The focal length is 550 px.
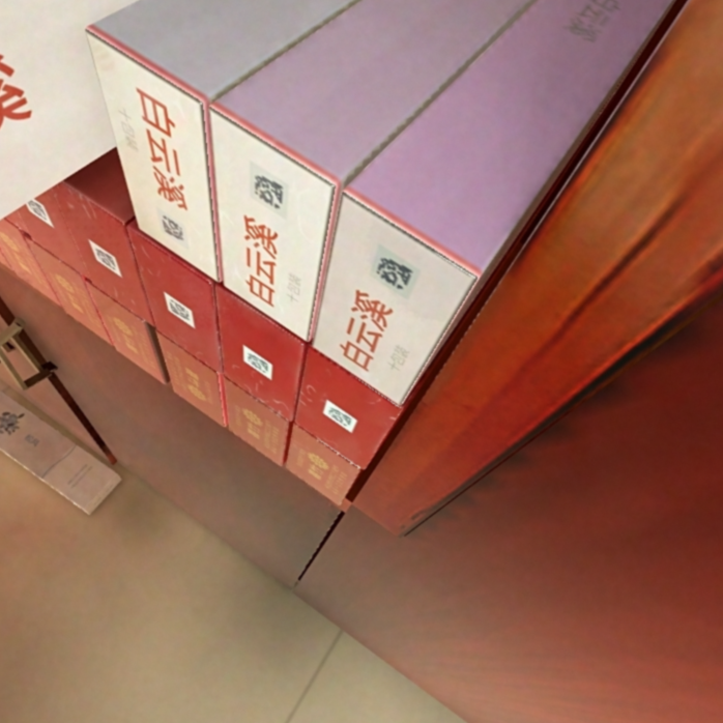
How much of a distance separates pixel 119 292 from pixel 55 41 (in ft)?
0.475

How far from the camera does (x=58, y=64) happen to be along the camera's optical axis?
19.5 centimetres

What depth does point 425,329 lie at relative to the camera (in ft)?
0.579

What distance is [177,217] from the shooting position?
0.704 feet

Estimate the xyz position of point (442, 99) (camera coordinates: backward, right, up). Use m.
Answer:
(-0.177, 0.027, 0.085)

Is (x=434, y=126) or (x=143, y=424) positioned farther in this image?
(x=143, y=424)

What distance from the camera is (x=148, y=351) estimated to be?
0.364 meters

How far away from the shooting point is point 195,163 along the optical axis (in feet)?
0.595

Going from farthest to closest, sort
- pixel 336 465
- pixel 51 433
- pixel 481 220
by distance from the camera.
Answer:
pixel 51 433
pixel 336 465
pixel 481 220

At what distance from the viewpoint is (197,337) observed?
0.293 meters

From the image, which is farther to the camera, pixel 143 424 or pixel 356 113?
pixel 143 424

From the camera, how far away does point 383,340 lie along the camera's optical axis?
0.195 m

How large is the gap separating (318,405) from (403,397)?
0.067 meters

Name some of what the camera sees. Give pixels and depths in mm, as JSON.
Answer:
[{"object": "red carton", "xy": [161, 270], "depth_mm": 256}]

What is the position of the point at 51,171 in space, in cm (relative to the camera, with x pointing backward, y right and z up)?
(-22.1, -12.3, 7.6)

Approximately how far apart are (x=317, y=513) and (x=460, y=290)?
360 millimetres

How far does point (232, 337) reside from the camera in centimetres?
26.8

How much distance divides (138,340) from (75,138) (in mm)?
160
